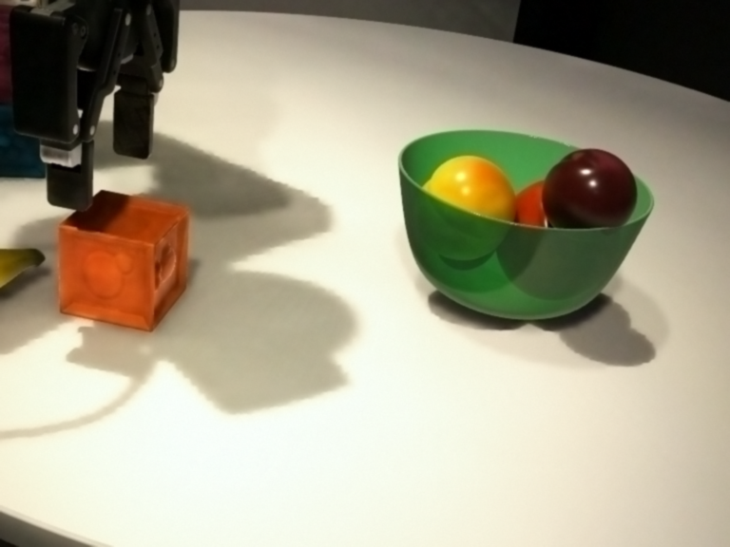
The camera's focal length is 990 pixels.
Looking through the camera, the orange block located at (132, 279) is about 0.528 meters away.
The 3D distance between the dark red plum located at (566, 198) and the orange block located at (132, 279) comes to 0.236 meters.
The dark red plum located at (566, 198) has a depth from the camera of 0.530 meters.
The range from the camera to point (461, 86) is 1.047 meters.
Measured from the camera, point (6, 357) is 0.499 meters away.
